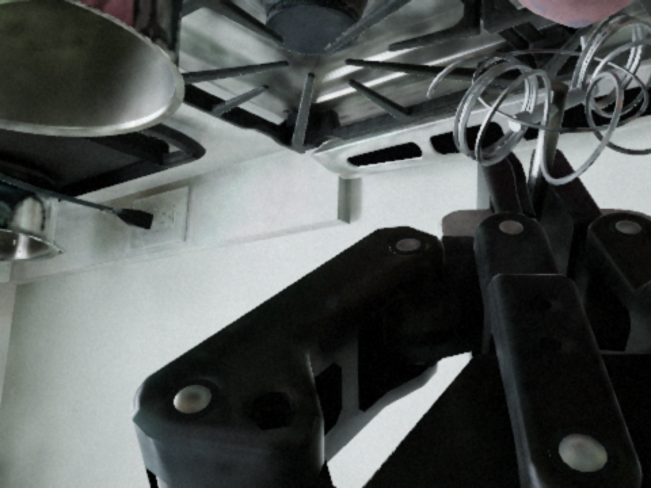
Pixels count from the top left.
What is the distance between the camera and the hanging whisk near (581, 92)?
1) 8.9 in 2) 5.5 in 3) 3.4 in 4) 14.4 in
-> 2)
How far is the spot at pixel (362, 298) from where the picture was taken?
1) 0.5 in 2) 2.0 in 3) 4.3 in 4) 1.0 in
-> 3)
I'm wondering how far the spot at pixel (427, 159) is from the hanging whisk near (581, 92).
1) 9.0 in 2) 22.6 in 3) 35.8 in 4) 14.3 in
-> 2)
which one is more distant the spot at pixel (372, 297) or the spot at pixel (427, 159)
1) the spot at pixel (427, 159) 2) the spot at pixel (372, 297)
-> 1)
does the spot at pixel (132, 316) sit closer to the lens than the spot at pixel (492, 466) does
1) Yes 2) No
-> 2)
